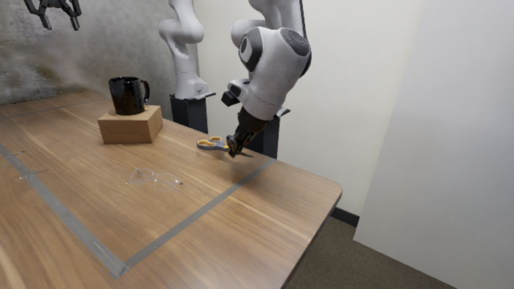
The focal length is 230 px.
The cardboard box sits 73.5 cm from the camera.
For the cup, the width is 12.9 cm.
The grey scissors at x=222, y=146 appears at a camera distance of 66.8 cm.
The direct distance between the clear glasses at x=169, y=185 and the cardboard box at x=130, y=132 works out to 32.2 cm.
